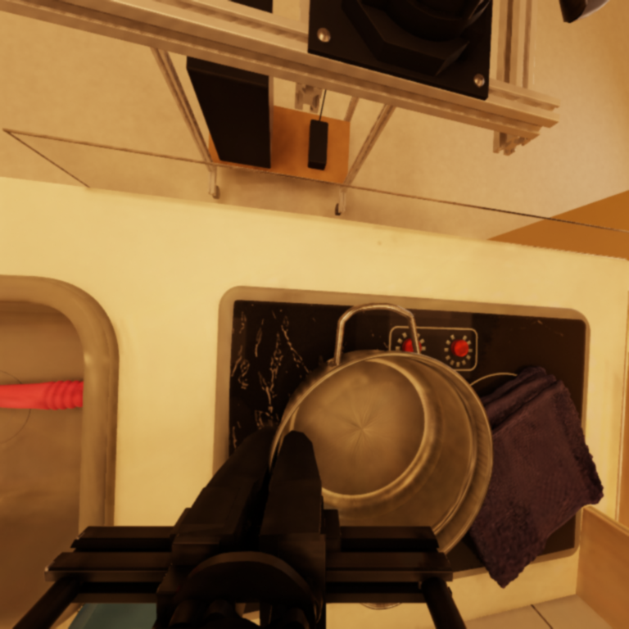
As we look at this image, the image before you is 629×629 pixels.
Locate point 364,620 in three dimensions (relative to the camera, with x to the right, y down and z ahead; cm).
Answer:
(3.3, 20.3, 14.2)

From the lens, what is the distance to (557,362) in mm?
164

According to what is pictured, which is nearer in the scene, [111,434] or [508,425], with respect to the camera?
[111,434]

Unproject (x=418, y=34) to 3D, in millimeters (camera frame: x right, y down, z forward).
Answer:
(68, -182, 139)

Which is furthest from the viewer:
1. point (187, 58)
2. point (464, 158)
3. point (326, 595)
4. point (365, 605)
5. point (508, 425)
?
point (464, 158)

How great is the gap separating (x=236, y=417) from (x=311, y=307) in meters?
0.077

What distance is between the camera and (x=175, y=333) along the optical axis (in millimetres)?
120

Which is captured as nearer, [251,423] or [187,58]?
[251,423]

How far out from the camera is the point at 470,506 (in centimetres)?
9.6

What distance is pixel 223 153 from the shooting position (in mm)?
643

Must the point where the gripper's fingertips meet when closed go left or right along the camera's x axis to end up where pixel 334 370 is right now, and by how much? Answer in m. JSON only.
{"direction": "right", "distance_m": 0.023}

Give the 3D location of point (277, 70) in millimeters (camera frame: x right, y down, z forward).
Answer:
(-26, -174, 152)

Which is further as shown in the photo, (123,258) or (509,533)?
(509,533)

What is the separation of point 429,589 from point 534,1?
0.425 m

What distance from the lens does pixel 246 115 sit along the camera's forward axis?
51.6cm

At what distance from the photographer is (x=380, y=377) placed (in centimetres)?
11.6

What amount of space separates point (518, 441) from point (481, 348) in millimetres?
64

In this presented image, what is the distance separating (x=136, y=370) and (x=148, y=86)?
1.099m

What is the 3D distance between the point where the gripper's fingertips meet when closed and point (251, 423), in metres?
0.031

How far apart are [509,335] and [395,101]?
20.1cm

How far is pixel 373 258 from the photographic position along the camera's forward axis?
0.141 m

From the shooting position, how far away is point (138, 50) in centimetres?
71.1

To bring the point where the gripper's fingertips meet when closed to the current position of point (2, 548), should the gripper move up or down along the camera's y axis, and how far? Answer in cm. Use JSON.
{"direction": "down", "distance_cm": 8.1}

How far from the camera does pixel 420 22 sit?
133 millimetres

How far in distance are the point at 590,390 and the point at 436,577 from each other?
0.771 feet

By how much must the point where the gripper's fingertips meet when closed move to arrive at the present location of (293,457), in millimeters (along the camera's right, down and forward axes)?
(8, -10, -21)

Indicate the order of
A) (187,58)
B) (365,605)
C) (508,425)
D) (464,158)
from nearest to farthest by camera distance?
1. (365,605)
2. (508,425)
3. (187,58)
4. (464,158)
